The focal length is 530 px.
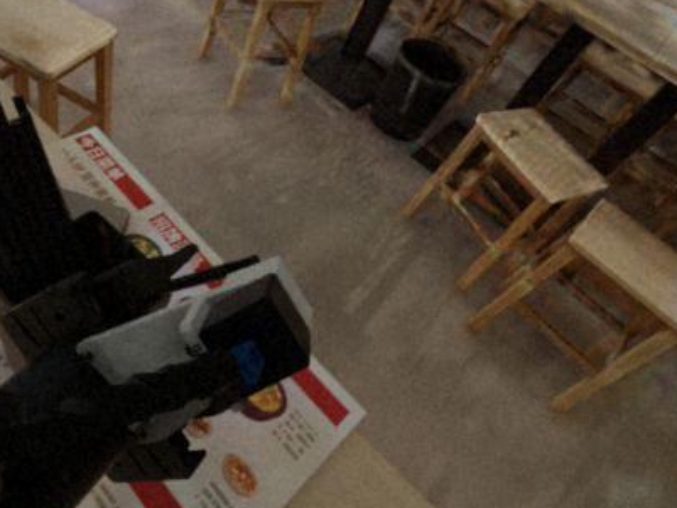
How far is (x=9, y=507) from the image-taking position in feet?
0.563

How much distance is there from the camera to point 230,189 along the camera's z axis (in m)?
1.587

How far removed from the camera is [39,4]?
1.094 meters

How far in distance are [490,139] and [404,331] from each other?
586 millimetres

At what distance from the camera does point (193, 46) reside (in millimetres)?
1928

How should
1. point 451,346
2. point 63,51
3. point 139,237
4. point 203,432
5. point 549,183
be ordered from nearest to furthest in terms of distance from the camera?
point 203,432 → point 139,237 → point 63,51 → point 549,183 → point 451,346

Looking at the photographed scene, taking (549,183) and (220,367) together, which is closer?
(220,367)

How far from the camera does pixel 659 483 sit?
5.221ft

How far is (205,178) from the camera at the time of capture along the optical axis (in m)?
1.574

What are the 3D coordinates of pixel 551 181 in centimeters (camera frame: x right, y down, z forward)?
(53.2, -19.7, 143.0)

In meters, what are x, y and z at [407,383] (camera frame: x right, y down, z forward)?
(0.165, 0.325, 1.450)

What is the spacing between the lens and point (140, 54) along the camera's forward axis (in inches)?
70.32

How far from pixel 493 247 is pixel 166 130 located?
3.477 feet

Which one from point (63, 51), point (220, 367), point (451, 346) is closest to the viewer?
point (220, 367)

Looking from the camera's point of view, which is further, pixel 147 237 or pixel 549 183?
pixel 549 183

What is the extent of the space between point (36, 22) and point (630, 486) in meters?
1.854

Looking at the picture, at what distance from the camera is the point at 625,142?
176.5cm

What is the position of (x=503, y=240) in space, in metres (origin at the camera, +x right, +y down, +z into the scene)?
(0.444, -0.049, 1.547)

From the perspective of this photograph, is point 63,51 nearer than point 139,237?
No

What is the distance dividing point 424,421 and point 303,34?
1.235m

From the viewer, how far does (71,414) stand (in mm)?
95

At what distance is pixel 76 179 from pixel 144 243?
0.346 feet

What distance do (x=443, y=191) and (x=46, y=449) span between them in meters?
1.647
